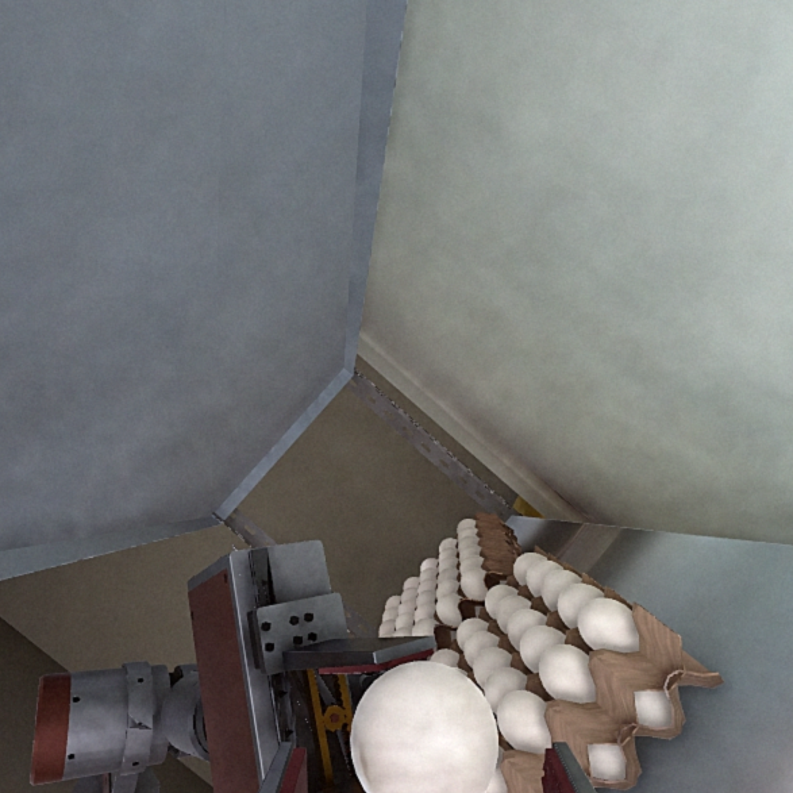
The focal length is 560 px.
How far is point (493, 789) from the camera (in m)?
0.413
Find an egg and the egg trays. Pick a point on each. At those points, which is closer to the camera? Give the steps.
Egg: pixel (410, 722), depth: about 13.8 cm
Egg trays: pixel (620, 761), depth: about 39.4 cm
Depths: 13.8 < 39.4
Closer: egg
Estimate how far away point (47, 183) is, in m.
0.214
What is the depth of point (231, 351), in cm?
51.9
